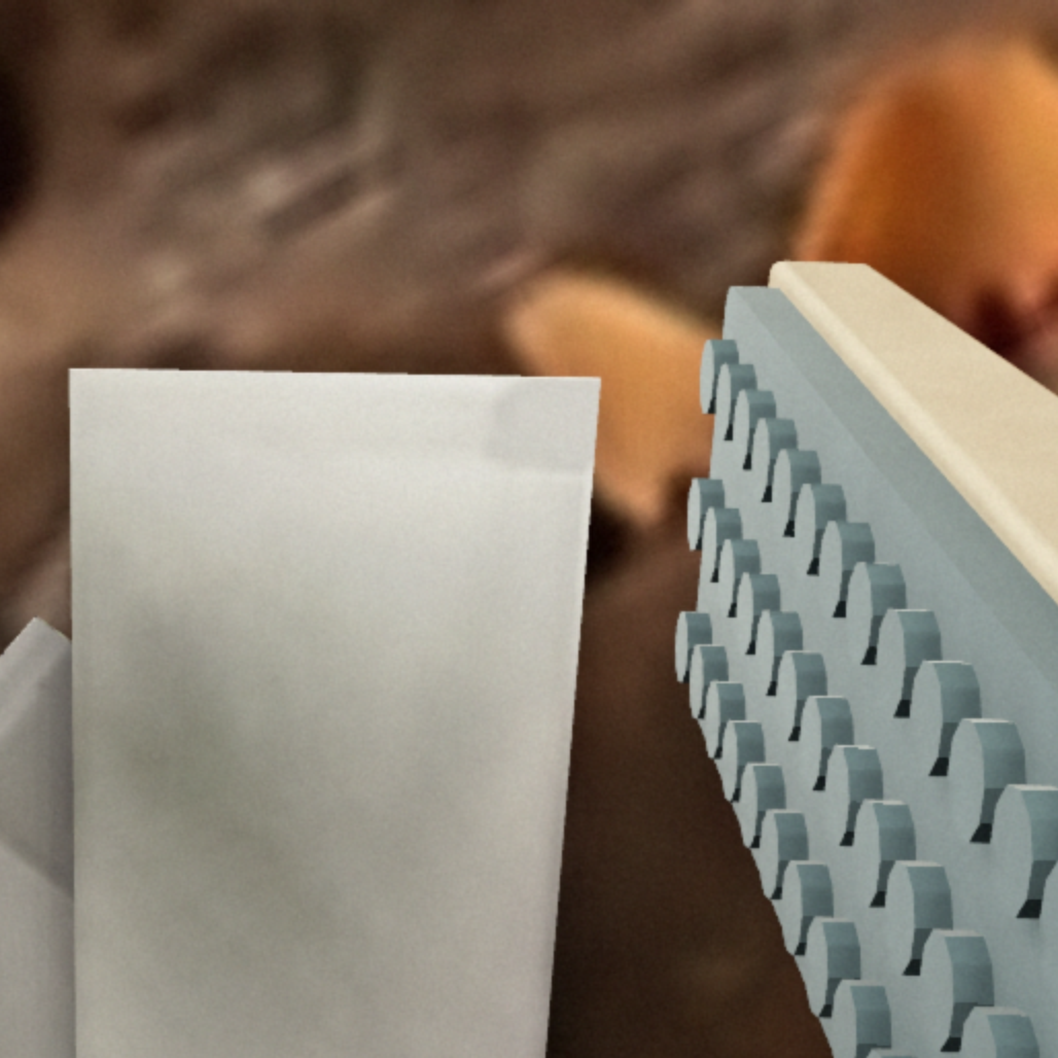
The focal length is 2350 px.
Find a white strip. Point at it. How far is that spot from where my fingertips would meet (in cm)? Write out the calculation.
Where the fingertips would meet: at (306, 486), depth ~ 10.1 cm
White strip: at (377, 750), depth ~ 11.3 cm
Forward = object depth - fingertip depth = 11.3 - 10.1 = 1.2 cm
Right of the fingertips ~ 0.3 cm
Down from the fingertips ~ 1.2 cm
Straight-line distance = sqrt(forward**2 + right**2 + down**2) = sqrt(1.2**2 + 0.3**2 + 1.2**2) = 1.7 cm
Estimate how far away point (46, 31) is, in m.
0.109
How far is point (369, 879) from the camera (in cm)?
11.5
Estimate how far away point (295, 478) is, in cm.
10.8
